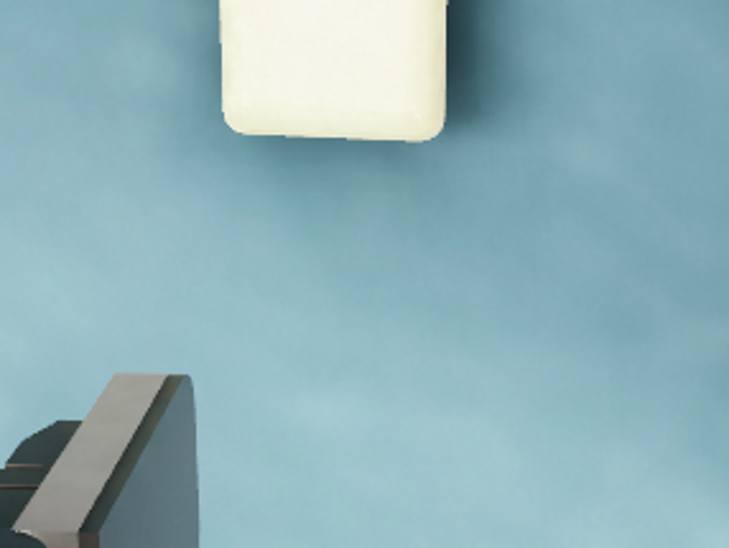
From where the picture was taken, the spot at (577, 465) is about 217 millimetres away.
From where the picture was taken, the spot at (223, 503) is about 223 millimetres away.
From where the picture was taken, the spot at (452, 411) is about 216 millimetres away.
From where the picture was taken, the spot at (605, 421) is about 215 millimetres away.
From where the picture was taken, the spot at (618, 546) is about 220 millimetres away.
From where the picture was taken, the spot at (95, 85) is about 206 millimetres away.
